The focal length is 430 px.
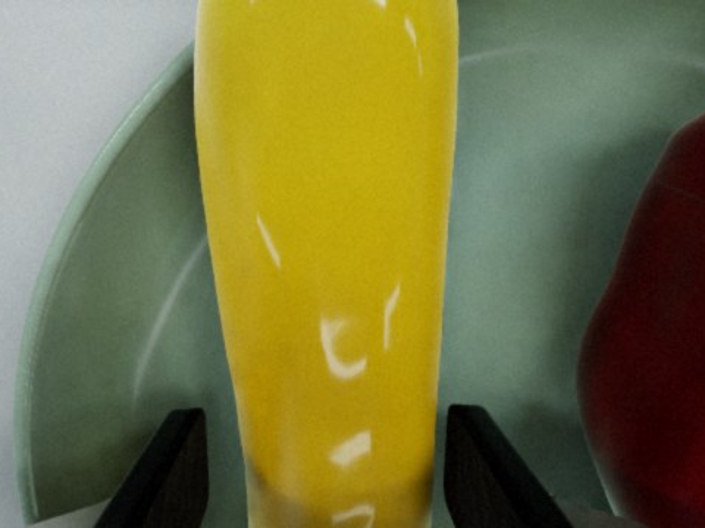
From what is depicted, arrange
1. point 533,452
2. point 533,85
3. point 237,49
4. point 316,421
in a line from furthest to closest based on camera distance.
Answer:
point 533,452, point 533,85, point 316,421, point 237,49

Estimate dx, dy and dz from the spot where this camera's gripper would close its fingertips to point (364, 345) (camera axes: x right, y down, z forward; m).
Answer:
(0.007, -0.027, -0.034)

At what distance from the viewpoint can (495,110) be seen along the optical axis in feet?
0.298

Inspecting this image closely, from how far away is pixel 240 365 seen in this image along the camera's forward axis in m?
0.064

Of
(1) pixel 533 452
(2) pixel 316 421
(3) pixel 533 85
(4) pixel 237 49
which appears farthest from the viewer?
(1) pixel 533 452

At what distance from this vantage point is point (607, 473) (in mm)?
85

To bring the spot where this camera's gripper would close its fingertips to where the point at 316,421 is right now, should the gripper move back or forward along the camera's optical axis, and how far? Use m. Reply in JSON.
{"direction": "back", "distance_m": 0.029}

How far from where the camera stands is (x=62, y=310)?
0.071 meters

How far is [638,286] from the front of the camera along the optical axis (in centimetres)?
8.5

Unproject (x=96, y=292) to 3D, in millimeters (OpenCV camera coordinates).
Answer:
(-47, 5, 75)

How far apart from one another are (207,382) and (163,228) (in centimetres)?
3.9

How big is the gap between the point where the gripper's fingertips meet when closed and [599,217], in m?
0.076

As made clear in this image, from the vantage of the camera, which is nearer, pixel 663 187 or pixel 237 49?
pixel 237 49

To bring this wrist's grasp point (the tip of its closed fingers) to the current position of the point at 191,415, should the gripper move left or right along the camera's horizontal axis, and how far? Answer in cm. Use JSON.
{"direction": "left", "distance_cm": 2.4}

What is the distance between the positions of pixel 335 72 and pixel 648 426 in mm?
75

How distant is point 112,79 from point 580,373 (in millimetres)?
117

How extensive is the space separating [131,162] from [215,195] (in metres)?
0.026

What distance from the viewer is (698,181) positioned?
0.071 meters

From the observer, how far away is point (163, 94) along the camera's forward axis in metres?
0.062

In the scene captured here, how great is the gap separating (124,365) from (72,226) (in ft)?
0.115

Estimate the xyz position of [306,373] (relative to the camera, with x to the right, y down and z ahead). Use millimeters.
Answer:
(-6, 15, 58)

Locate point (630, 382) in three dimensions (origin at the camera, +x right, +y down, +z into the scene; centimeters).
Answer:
(4.8, 2.1, 7.9)

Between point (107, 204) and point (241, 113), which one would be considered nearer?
point (241, 113)

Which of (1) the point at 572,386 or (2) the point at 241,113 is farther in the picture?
(1) the point at 572,386

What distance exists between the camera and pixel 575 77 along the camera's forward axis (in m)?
0.089

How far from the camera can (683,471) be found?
0.070 meters

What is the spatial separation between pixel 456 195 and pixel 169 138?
59mm
